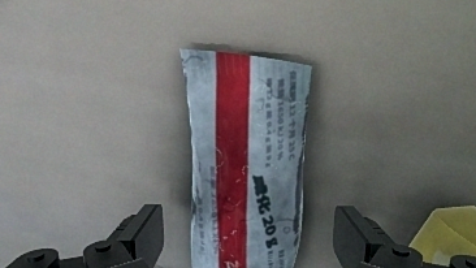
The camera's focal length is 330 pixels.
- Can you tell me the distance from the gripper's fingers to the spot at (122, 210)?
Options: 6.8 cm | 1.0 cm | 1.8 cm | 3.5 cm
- 6.8 cm
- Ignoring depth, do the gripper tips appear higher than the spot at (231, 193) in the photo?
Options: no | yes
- no
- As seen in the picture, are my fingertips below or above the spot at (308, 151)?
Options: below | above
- below
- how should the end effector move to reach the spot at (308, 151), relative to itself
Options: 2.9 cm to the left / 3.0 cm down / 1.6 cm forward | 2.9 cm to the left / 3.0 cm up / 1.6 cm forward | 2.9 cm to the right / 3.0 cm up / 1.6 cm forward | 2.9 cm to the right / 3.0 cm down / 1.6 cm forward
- 2.9 cm to the right / 3.0 cm up / 1.6 cm forward
